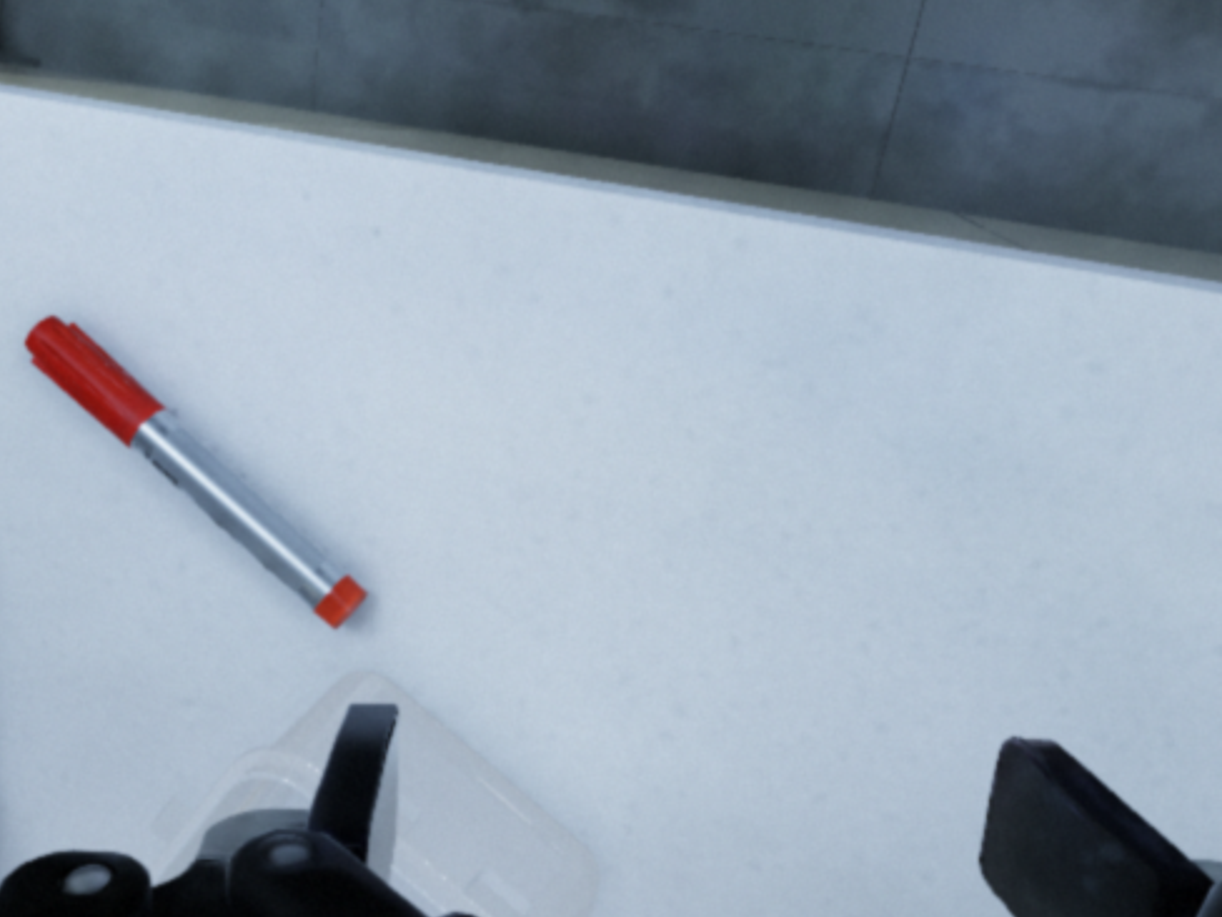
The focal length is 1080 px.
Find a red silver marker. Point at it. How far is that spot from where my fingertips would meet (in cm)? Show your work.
Where the fingertips would meet: at (674, 742), depth ~ 16.7 cm
Red silver marker: at (261, 517), depth ~ 34.7 cm
Ahead = object depth - fingertip depth = 34.7 - 16.7 = 18.0 cm
Right of the fingertips ~ -9.7 cm
Down from the fingertips ~ -3.8 cm
Total distance = sqrt(ahead**2 + right**2 + down**2) = sqrt(18.0**2 + (-9.7)**2 + (-3.8)**2) = 20.8 cm
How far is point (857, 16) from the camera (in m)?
1.000
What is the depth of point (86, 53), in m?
1.252
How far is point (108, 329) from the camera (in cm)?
35.9
